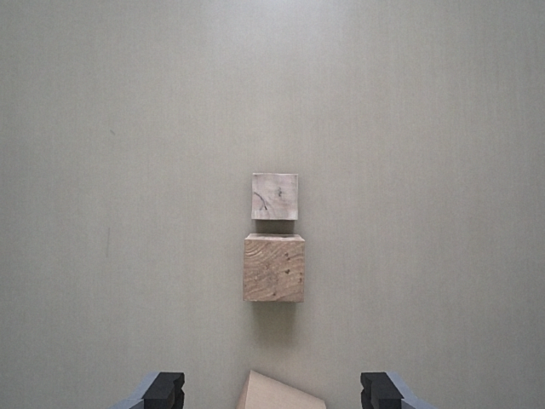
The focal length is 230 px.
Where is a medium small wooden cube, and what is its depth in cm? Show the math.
Position in the image: (278, 258)
Edge pixels: (273, 301), (274, 234)
Size in pixels = sqrt((274 - 273)^2 + (301 - 234)^2) = 67 px
Actual size ≈ 5.7 cm
Distance = focal length * actual size / size in pixels = 230 * 5.7 / 67 = 19.6 cm
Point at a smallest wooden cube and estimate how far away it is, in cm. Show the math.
Position in the image: (280, 192)
Edge pixels: (274, 173), (274, 219)
Size in pixels = 219 - 173 = 46 px
Actual size ≈ 3.9 cm
Distance = focal length * actual size / size in pixels = 230 * 3.9 / 46 = 19.5 cm
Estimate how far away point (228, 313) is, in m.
0.234
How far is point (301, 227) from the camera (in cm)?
23.7
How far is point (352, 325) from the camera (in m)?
0.233
